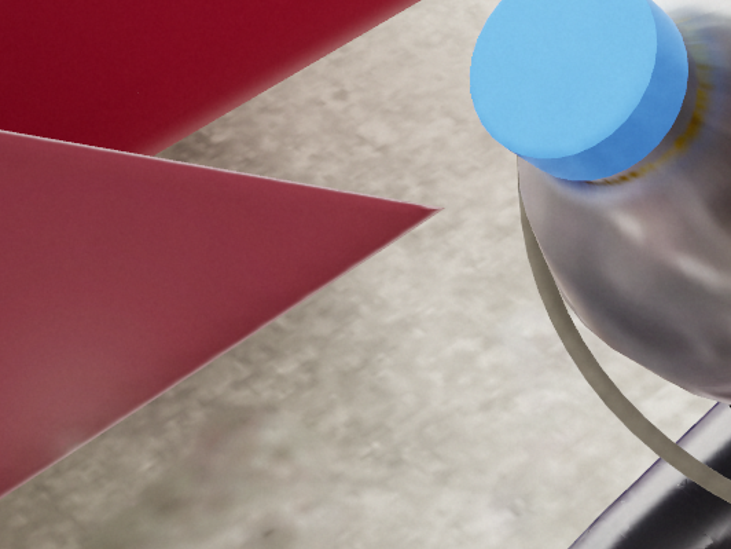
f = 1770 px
how far the point at (661,76) from the point at (689,43)
Measure in mm. Leave out the unit. 23
distance from camera to the point at (689,43)? Measure in mm. Leave out the unit. 281
Has the point at (594,266) got more than 100mm of space between it and the camera? Yes or no? Yes.
